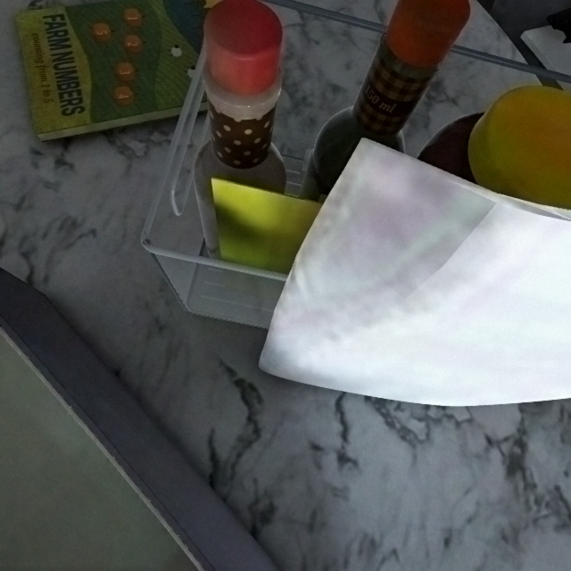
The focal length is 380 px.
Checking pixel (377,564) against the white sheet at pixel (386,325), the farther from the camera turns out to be pixel (377,564).
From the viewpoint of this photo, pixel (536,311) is 6.6 centimetres away.
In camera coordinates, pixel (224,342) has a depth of 26.7 centimetres.
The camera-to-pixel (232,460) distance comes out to 24.7 centimetres.
